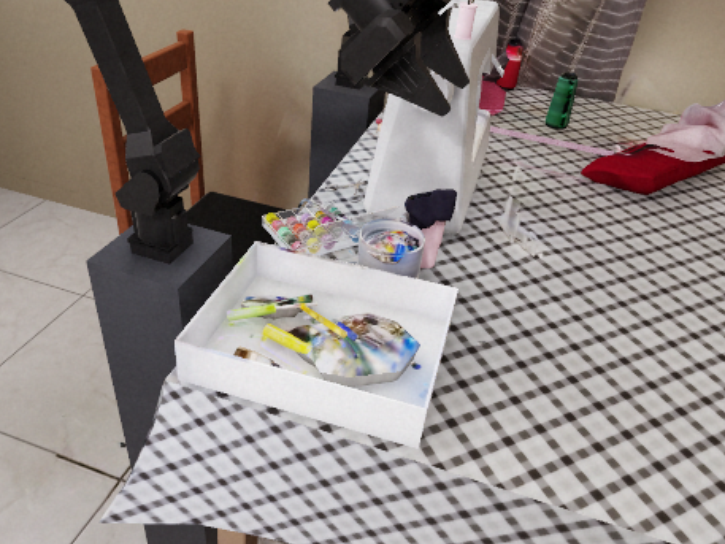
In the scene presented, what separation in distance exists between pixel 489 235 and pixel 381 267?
0.268 metres

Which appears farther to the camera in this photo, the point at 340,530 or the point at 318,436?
the point at 340,530

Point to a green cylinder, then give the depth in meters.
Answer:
(560, 103), 1.283 meters

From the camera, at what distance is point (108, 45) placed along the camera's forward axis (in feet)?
2.153

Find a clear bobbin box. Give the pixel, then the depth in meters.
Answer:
[345,226], 0.780 meters

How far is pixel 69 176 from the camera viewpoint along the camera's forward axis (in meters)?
2.212

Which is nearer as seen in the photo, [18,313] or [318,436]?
[318,436]

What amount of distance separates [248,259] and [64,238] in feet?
5.419

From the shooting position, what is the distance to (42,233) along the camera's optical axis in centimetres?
212.0

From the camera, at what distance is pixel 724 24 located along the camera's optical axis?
1353 millimetres

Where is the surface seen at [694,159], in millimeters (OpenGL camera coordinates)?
(608, 207, -1113)

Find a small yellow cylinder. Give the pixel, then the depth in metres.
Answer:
[286, 340], 0.673 metres

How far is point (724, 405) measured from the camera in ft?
2.237

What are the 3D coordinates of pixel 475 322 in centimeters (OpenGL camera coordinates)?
(14.2, -6.4, -75.8)

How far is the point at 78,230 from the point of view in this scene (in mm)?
2157

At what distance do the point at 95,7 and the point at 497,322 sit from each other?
58.8 cm

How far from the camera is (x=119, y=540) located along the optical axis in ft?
4.119

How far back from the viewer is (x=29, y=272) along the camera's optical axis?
6.369 feet

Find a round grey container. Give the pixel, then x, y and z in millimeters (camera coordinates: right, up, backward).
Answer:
(413, 268), at (63, 4, -746)

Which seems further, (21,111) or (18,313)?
(21,111)

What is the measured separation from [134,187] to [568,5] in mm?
1115
